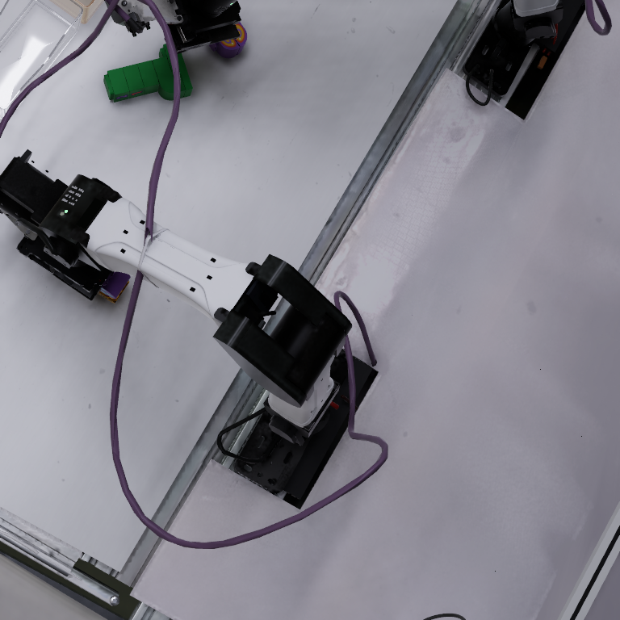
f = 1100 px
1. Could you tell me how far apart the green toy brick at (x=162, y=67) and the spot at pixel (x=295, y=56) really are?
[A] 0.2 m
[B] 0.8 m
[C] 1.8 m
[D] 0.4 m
A
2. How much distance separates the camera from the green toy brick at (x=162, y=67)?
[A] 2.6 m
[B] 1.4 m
B
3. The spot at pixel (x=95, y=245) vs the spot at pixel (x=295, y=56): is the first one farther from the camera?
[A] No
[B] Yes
A
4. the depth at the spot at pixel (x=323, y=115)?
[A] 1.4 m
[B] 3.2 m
A
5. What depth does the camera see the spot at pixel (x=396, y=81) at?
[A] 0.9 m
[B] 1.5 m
B
